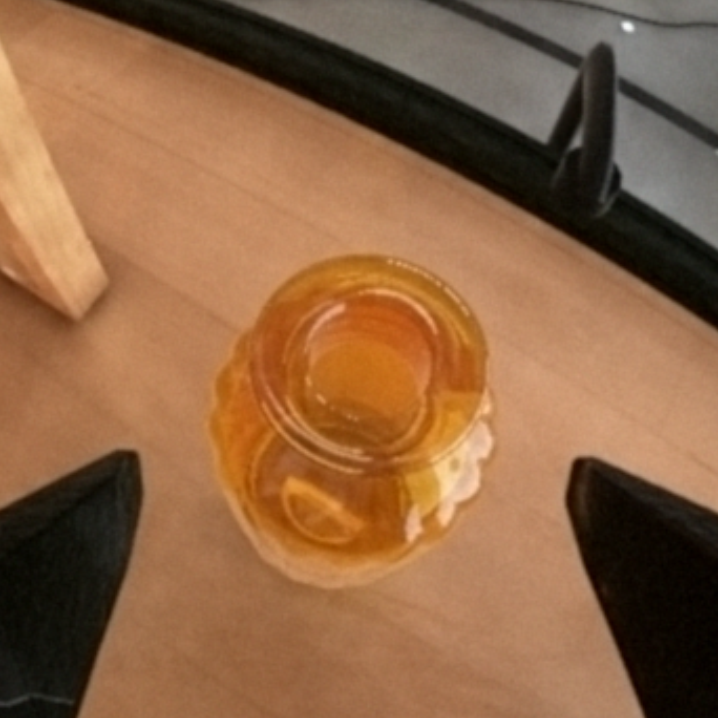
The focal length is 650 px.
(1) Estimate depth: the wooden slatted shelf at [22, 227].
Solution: 15.5 centimetres.
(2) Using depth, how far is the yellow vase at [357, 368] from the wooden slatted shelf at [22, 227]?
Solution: 9.8 centimetres.
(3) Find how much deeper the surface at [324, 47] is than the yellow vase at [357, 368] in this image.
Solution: 7.1 centimetres.
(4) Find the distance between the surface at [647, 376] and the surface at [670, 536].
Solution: 14.4 centimetres.
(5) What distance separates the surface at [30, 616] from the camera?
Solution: 6.9 centimetres.
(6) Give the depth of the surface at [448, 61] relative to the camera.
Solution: 134.0 centimetres.
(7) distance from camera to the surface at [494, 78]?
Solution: 133.0 centimetres.
